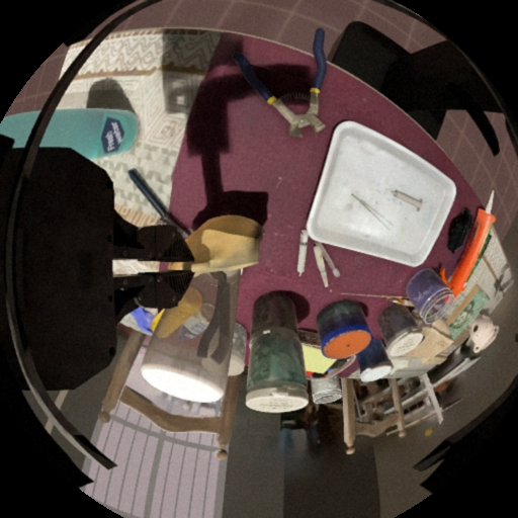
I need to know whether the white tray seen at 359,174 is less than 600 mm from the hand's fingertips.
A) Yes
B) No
A) Yes
